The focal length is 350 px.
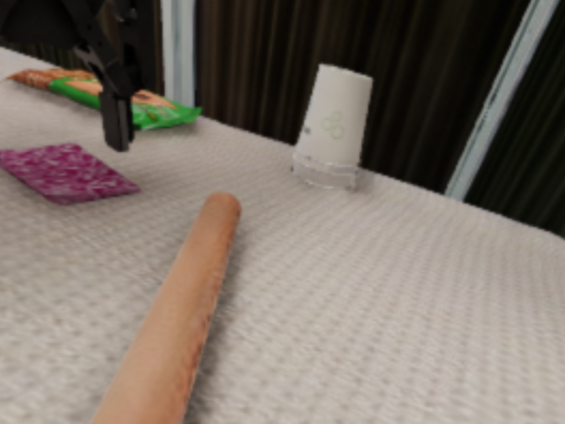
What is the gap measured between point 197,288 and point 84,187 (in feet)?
0.506

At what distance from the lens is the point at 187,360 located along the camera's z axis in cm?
11.9

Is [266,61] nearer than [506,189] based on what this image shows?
No

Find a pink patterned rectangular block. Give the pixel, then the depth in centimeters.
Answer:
(71, 168), 29.2 centimeters

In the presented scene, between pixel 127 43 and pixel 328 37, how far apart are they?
1.174ft

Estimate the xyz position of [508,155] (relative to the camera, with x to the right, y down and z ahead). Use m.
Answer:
(0.333, -0.074, 0.486)

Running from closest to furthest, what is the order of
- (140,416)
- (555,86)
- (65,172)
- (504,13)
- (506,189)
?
(140,416) < (65,172) < (555,86) < (506,189) < (504,13)

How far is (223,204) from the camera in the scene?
233 mm

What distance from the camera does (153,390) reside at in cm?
10.3

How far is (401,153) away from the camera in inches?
24.64

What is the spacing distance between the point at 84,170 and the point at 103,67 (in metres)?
0.073

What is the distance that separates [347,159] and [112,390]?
0.995 ft

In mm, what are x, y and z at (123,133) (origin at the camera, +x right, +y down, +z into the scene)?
(-112, -48, 296)

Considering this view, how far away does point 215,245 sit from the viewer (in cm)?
18.9

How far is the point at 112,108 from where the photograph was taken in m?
0.291

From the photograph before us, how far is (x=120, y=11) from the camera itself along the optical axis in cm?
27.9

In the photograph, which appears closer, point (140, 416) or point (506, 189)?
point (140, 416)

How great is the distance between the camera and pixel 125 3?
0.280 m
